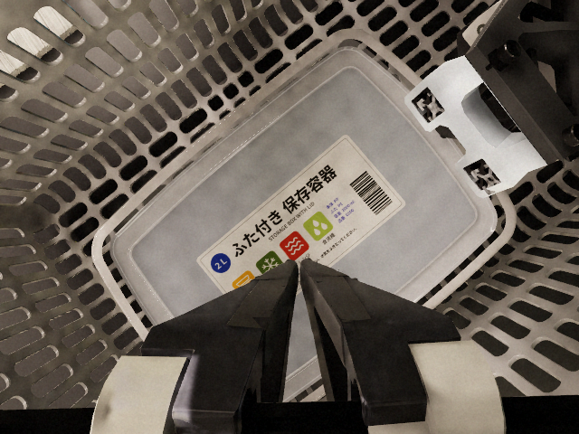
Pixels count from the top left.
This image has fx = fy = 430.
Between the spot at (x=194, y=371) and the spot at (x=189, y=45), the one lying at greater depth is the spot at (x=189, y=45).
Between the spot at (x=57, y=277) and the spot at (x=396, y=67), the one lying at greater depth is the spot at (x=57, y=277).
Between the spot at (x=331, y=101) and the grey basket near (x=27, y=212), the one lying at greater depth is the grey basket near (x=27, y=212).
